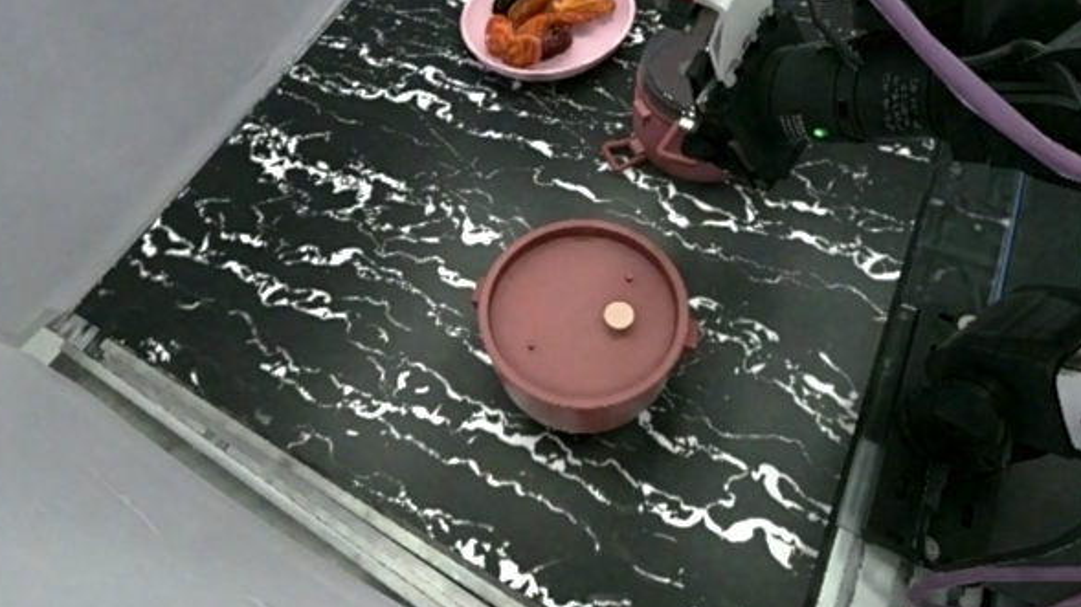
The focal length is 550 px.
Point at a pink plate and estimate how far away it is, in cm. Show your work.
Pixel: (590, 33)
Edge pixels: (460, 19), (632, 19)
Apparent span = 632 - 460 = 172 px
Actual span ≈ 19.8 cm
Depth = focal length * actual span / apparent span = 550 * 19.8 / 172 = 63.3 cm
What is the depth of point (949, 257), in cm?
47.1
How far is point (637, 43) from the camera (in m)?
0.631
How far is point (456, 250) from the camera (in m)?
0.535
